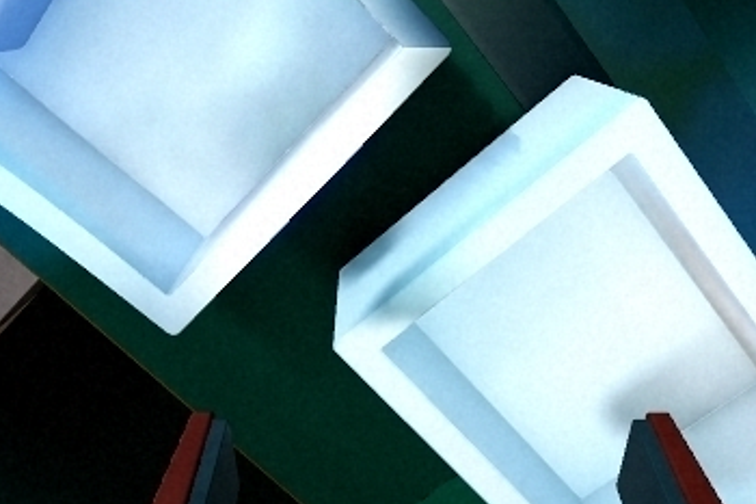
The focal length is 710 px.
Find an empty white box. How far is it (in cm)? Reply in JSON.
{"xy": [489, 342], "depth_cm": 47.0}
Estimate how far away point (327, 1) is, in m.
0.385
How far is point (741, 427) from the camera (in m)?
0.469
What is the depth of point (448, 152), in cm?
43.8
